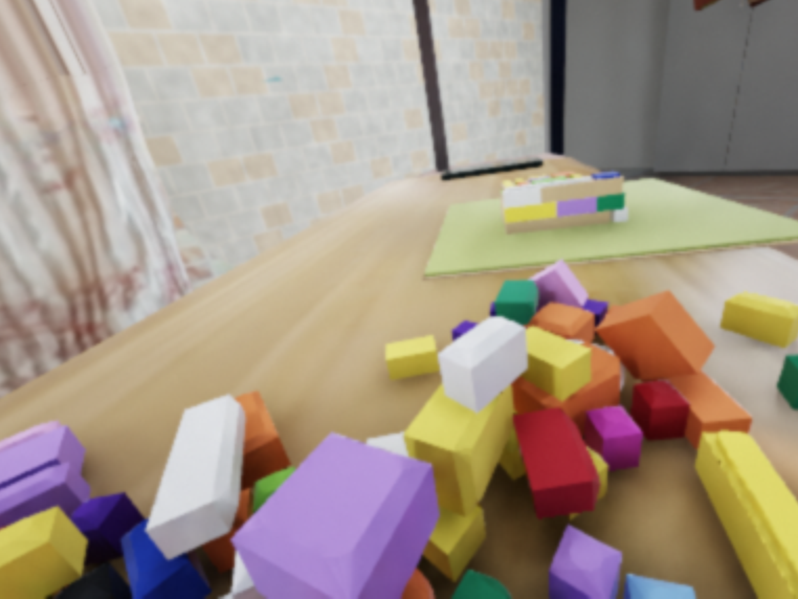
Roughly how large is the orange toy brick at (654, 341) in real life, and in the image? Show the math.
True span: about 1.9 cm
Opposite edges: (625, 366), (688, 314)
Span in pixels = sqrt((688 - 625)^2 + (366 - 314)^2) = 82 px
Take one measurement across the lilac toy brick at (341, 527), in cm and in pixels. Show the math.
True span: about 1.9 cm
Opposite edges: (264, 503), (422, 554)
Span in pixels = sqrt((422 - 264)^2 + (554 - 503)^2) = 166 px
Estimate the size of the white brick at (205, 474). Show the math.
True span: about 3.3 cm
Opposite edges: (180, 554), (230, 396)
Span in pixels = sqrt((230 - 180)^2 + (554 - 396)^2) = 166 px
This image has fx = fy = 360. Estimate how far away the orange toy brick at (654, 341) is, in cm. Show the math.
Distance from the camera = focal length * true span / span in pixels = 360 * 1.9 / 82 = 8.3 cm
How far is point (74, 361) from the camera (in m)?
0.17
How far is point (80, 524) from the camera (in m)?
0.07
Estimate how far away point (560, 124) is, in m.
0.88
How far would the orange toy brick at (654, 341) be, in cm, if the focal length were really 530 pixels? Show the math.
Distance from the camera = focal length * true span / span in pixels = 530 * 1.9 / 82 = 12.3 cm
